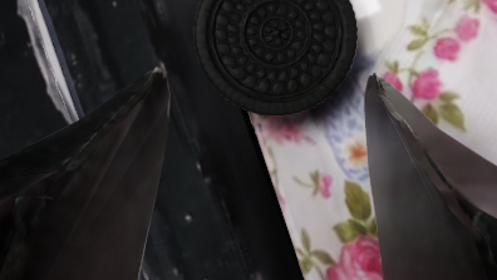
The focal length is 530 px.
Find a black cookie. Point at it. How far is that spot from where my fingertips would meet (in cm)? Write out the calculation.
Where the fingertips would meet: pixel (267, 59), depth ≈ 13.6 cm
Black cookie: pixel (277, 9), depth ≈ 14.8 cm
Forward = object depth − fingertip depth = 14.8 − 13.6 = 1.2 cm
Right of the fingertips ≈ 0.2 cm
Down from the fingertips ≈ -1.5 cm
Total distance = √(forward² + right² + down²) = √(1.2² + 0.2² + (-1.5)²) = 1.9 cm
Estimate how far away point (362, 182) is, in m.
0.162
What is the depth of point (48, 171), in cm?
8.3
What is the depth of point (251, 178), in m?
0.178
